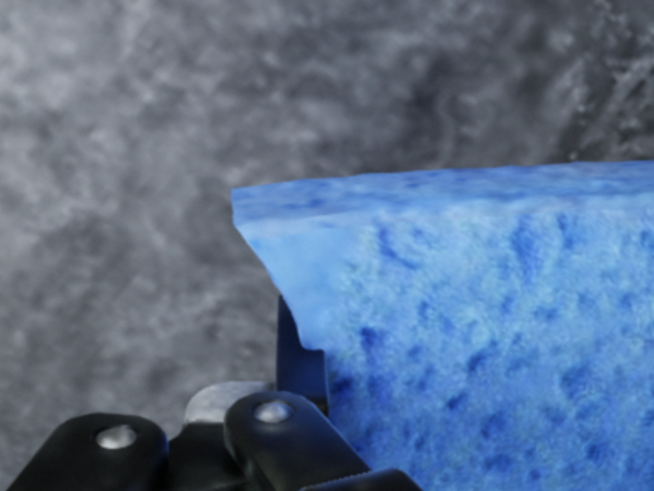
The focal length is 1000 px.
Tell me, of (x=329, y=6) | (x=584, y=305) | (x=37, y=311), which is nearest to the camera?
(x=584, y=305)

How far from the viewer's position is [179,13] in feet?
0.823

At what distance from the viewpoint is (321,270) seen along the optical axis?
0.141 m

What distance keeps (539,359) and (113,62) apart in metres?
0.152

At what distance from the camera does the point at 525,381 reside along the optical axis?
0.484 feet

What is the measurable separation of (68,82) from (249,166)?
2.01 inches

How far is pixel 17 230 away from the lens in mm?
270

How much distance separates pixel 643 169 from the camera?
0.153 meters

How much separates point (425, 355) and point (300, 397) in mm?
27

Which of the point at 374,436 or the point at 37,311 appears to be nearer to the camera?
the point at 374,436

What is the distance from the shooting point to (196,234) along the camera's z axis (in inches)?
10.73

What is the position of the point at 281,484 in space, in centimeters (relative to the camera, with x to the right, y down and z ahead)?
(-0.5, 2.6, 10.8)

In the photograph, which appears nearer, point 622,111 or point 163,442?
point 163,442

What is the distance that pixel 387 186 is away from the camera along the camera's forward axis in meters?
0.152

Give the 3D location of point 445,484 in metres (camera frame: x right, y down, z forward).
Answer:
(0.018, 0.036, 0.153)

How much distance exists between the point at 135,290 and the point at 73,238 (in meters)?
0.022

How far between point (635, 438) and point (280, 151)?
5.48 inches

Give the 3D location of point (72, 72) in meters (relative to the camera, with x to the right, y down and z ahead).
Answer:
(-0.065, -0.044, 0.255)

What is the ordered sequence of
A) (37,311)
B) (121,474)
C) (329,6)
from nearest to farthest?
1. (121,474)
2. (329,6)
3. (37,311)

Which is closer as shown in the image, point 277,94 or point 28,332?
point 277,94

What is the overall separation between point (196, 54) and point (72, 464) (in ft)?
0.529

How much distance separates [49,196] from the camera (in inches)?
10.51

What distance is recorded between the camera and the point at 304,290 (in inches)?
5.58
